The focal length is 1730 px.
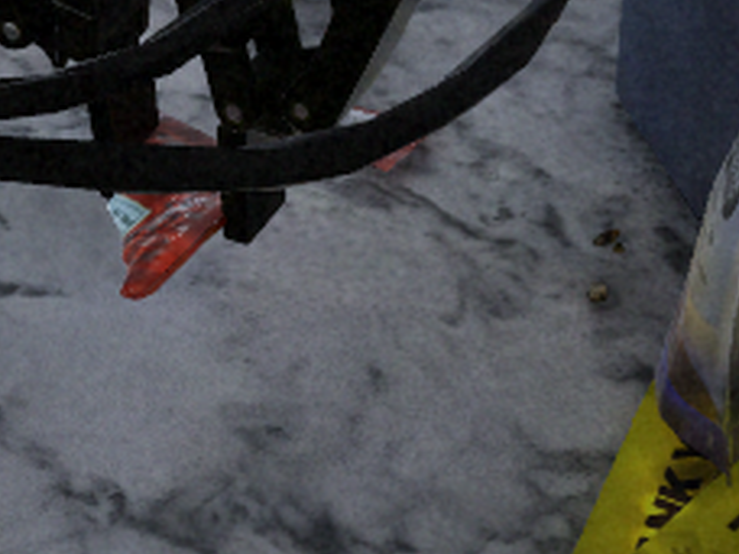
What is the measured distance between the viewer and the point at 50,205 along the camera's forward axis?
25.06 inches

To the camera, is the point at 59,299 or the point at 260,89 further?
the point at 59,299

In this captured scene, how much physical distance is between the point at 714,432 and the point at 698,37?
144mm

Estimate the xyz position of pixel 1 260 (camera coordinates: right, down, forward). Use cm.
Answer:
(-13.2, -0.5, 61.1)

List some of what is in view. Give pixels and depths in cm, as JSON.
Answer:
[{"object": "yellow packaging", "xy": [630, 503], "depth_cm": 51.8}]

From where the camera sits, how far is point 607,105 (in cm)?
69.0

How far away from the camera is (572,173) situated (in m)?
0.655

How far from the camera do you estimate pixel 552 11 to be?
22.0cm

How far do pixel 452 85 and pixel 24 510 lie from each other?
0.346 metres

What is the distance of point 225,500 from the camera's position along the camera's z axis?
0.525 meters

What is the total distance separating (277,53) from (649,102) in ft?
0.899

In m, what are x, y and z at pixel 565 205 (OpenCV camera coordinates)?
(0.071, -0.026, 0.639)

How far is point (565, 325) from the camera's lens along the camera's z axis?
58.8 cm

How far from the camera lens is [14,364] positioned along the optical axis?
0.569m

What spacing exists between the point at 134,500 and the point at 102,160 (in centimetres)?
35.9

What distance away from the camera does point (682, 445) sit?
53.8cm
